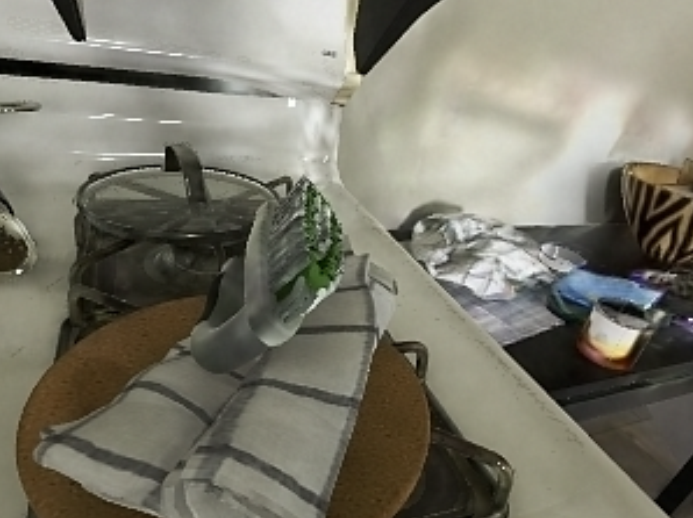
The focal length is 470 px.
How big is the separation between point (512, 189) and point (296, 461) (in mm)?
1043

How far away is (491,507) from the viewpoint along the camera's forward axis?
218mm

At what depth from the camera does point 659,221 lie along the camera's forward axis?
0.97 m

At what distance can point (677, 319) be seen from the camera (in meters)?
0.78

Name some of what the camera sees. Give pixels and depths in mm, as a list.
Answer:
- grate [452,440]: 214 mm
- small cup [612,335]: 626 mm
- white checked kitchen towel [215,433]: 126 mm
- scrub brush [238,300]: 213 mm
- glass pot lid [205,210]: 383 mm

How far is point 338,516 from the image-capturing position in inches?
6.29

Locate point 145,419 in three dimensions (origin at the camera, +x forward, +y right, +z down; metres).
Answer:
(0.149, -0.067, 0.056)

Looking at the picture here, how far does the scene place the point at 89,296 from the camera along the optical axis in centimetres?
29.3

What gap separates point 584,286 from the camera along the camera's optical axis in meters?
0.81

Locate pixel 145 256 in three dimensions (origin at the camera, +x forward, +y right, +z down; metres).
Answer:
(0.457, -0.191, 0.009)

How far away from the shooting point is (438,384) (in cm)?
31.1

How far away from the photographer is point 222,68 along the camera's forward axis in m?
0.53
